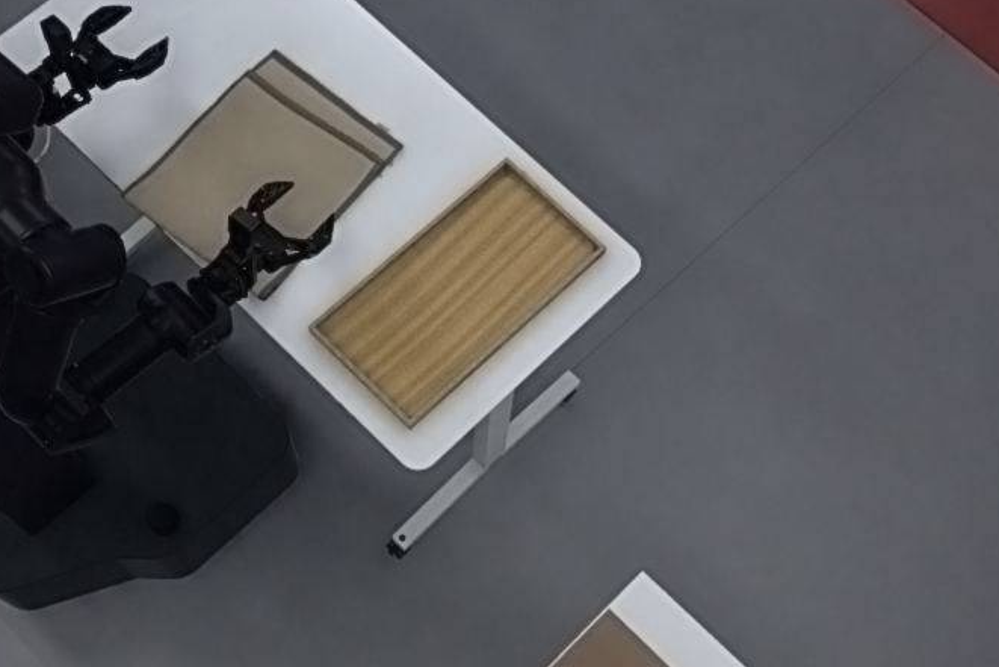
How long is the wooden tray at (501,282), in metres? Leave out the unit.

0.48

Width of the wooden tray at (501,282) please. Give it in metres. Leave out the unit.

0.24

